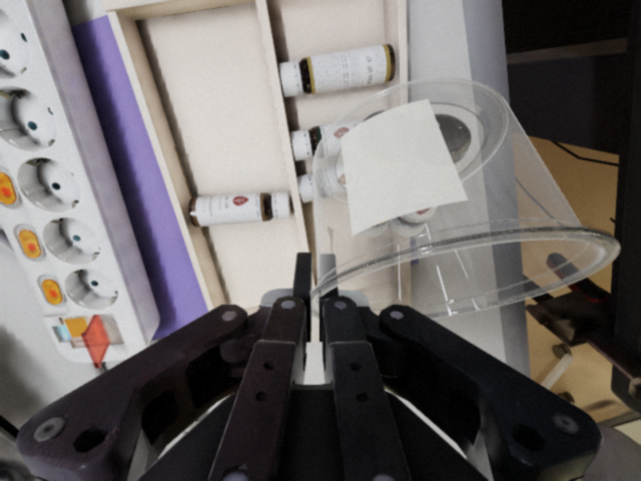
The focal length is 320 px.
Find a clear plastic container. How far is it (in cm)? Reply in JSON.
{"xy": [418, 238], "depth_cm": 9.4}
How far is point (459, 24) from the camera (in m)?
0.238
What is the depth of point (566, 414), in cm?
7.3
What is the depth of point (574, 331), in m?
0.361
